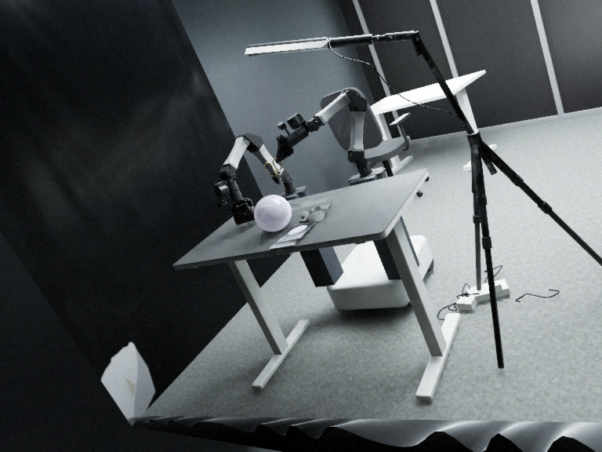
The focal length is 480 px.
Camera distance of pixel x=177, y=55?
3.53 m.
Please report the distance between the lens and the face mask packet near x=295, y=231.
2.06 m.
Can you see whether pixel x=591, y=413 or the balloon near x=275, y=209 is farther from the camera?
The balloon near x=275, y=209.
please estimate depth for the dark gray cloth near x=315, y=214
2.14 m.
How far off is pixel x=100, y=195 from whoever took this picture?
2.87 m.
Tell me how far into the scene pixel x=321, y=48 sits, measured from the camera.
2.01 m.
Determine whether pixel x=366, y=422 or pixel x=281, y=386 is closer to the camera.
Pixel x=366, y=422.
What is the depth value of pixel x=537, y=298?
2.37 m.
